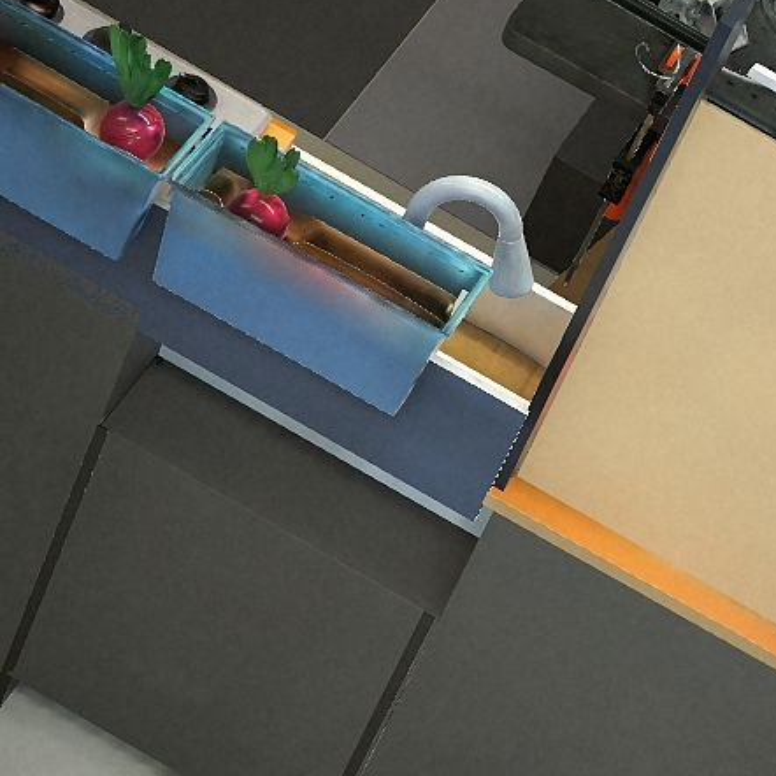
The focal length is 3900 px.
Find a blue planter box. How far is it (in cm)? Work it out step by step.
Location: (362, 265)
Opposite edges: (173, 191), (442, 342)
Size in the image = sqrt((442 - 173)^2 + (342 - 191)^2) = 308 px
True size ≈ 25.2 cm
Depth = focal length * true size / size in the image = 3900 * 25.2 / 308 = 319.1 cm
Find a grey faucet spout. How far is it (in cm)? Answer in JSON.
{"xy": [508, 274], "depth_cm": 327.1}
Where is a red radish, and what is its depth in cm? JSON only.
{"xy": [260, 158], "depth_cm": 316.1}
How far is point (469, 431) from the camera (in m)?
3.268
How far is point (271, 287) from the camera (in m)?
3.208
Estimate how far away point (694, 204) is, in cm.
308.4
